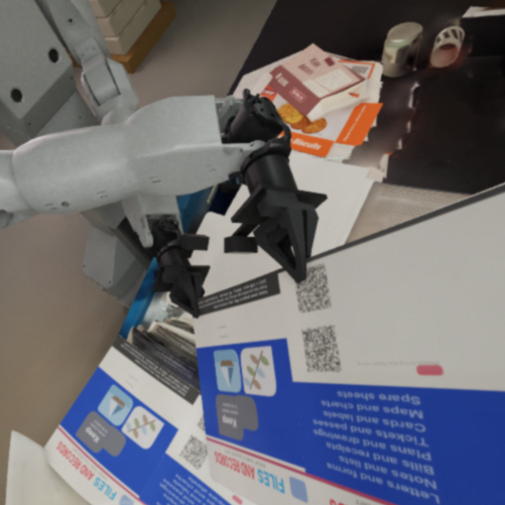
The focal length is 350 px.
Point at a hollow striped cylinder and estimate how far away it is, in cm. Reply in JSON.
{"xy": [453, 38], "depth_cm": 117.0}
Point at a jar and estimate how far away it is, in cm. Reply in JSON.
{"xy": [397, 57], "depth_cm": 122.0}
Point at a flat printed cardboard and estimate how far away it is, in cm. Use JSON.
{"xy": [112, 432], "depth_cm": 72.6}
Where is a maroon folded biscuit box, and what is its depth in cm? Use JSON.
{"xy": [307, 78], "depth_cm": 119.2}
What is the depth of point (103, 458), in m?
0.717
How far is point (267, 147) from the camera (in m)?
0.410
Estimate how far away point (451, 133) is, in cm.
113.4
